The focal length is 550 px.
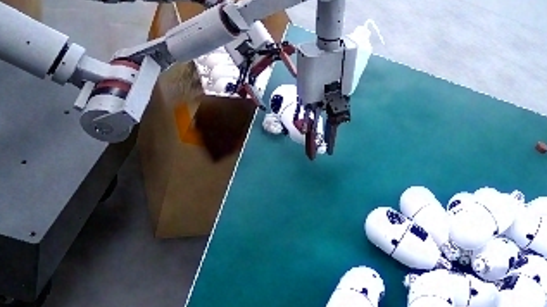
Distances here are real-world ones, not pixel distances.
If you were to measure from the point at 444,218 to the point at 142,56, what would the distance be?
0.55m

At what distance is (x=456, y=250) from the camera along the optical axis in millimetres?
895

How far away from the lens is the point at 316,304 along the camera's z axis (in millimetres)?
822

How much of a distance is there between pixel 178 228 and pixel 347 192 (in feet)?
2.62

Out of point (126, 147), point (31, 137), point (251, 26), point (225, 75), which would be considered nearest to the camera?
point (251, 26)

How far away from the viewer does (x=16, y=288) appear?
1.23 m

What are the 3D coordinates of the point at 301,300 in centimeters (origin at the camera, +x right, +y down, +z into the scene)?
(4.3, 21.0, 82.0)

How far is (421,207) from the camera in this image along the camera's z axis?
94.4 centimetres

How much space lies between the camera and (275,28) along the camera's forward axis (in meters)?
1.86

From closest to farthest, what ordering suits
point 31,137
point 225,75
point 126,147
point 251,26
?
point 251,26 < point 31,137 < point 126,147 < point 225,75

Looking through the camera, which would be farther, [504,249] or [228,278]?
[504,249]

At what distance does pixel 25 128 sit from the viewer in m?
1.34

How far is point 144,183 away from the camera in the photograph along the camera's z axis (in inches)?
72.25

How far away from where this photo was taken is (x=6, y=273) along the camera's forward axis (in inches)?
47.35

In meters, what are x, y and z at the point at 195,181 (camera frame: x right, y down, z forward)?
(-0.205, 0.073, 1.554)

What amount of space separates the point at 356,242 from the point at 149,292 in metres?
0.82

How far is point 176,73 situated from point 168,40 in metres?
0.77

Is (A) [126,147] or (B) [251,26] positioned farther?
(A) [126,147]

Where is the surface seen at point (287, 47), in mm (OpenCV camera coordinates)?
(27, -198, 1012)

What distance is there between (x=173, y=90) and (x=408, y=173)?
739mm

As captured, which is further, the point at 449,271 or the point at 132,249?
the point at 132,249

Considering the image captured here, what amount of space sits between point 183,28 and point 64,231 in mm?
696

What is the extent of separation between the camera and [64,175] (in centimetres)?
126.9
